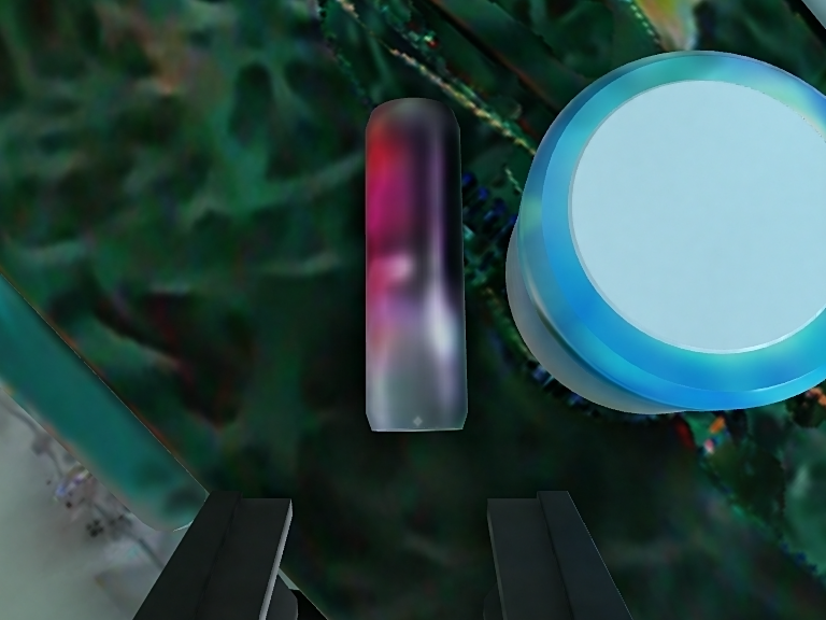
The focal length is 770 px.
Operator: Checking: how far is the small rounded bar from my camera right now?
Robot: About 133 mm.
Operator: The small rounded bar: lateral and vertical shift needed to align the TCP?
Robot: You'd go 4 mm to the right and 43 mm up.
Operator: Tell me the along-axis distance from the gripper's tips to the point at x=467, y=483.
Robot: That'd be 26 mm.
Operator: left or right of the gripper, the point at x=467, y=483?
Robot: My answer: right.
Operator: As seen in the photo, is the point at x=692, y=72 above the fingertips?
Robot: Yes.
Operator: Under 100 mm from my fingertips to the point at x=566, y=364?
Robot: Yes
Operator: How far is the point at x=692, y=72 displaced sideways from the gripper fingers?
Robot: My estimate is 45 mm to the right.
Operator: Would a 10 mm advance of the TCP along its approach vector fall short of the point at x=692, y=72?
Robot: Yes
